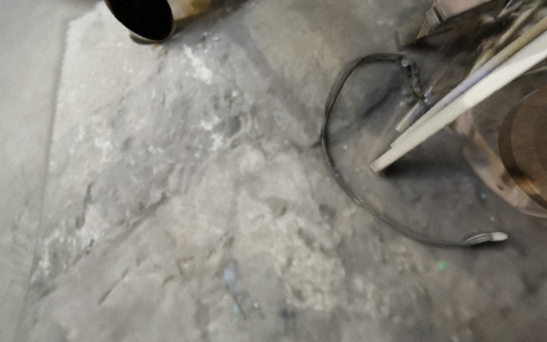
**Depth of the long cream strip @ [488, 83] from the viewer?
[a] 0.571 metres
[b] 0.846 metres
[c] 0.385 metres
[d] 0.260 metres**
d

**Depth ordering question: the spot at [505, 81] in front of the spot at [169, 15] relative to the camera?
[a] Yes
[b] No**
a

**what is distance of the cable @ [414, 79] to the camera
[a] 0.742 metres
[b] 0.408 metres**
b

**With the spot at [463, 98] as zero, what's the depth of the spot at [169, 30]?
[a] 0.385 metres
[b] 0.193 metres**
b

**please estimate depth for the spot at [126, 7]
[a] 0.427 metres
[b] 0.605 metres**
a

**what is distance of the spot at [381, 166] to the camera
[a] 0.401 metres
[b] 0.240 metres**
a

**Please report the distance between the lens and the spot at [135, 10].
[a] 0.434 metres
[b] 0.097 metres
[c] 0.263 metres
[d] 0.159 metres**
a

**Length of the straight line joining the long cream strip @ [488, 83] and the cable @ [414, 79]?
[a] 0.272 metres
[b] 0.715 metres
[c] 0.441 metres
[d] 0.168 metres**
d

